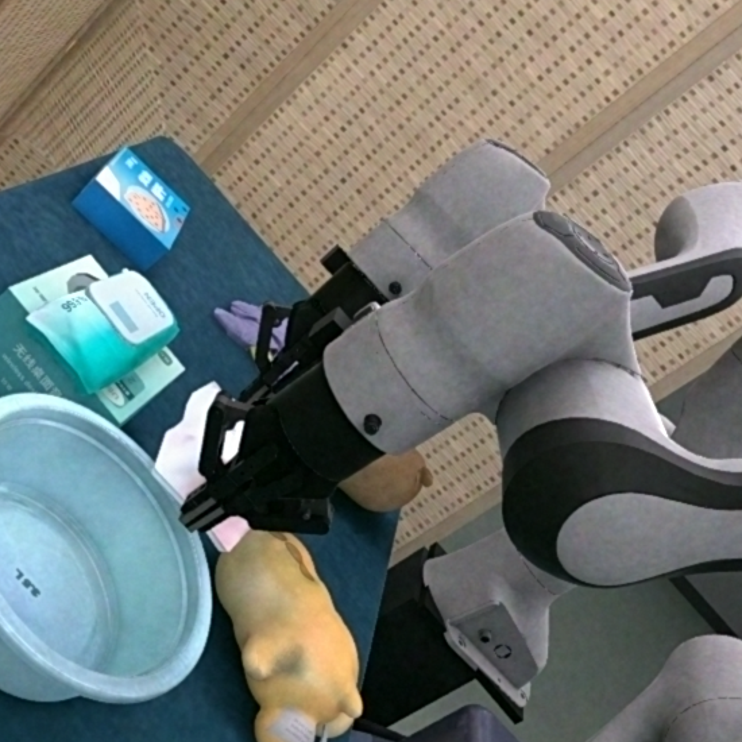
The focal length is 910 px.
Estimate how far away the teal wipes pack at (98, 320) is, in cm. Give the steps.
True size ~ 9.2 cm
Edges: (76, 293), (136, 368)
Size in pixels = sqrt((136 - 76)**2 + (368 - 293)**2) = 96 px
Distance = focal length * true size / size in pixels = 910 * 9.2 / 96 = 87.2 cm
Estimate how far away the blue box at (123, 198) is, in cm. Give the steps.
True size ~ 13.9 cm
Edges: (97, 173), (171, 244)
Size in pixels = sqrt((171 - 97)**2 + (244 - 173)**2) = 103 px
Distance = focal length * true size / size in pixels = 910 * 13.9 / 103 = 122.8 cm
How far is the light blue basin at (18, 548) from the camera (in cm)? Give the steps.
True size ~ 23.7 cm
Edges: (63, 700), (72, 402)
Size in pixels = sqrt((72 - 63)**2 + (700 - 402)**2) = 298 px
Distance = focal length * true size / size in pixels = 910 * 23.7 / 298 = 72.4 cm
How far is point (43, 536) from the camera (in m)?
0.797
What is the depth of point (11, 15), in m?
1.659
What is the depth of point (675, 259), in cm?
81.6
